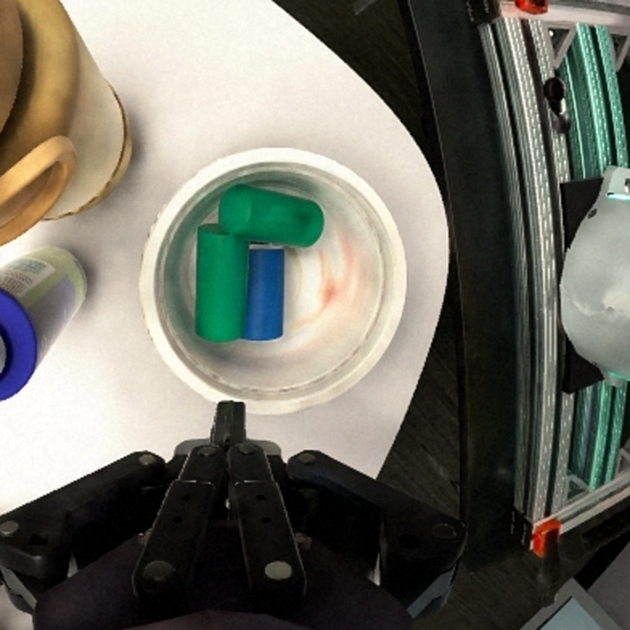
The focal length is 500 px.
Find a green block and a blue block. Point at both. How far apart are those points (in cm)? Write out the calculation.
Green block: at (217, 274), depth ≈ 28.4 cm
Blue block: at (264, 267), depth ≈ 30.0 cm
Difference across the image ≈ 2.8 cm
Depth difference = 30.0 - 28.4 = 1.6 cm
Distance = √(difference across the image² + depth difference²) = √(2.8² + 1.6²) = 3.2 cm
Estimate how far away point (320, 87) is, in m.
0.31
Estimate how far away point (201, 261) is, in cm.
28.6
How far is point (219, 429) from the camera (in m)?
0.17
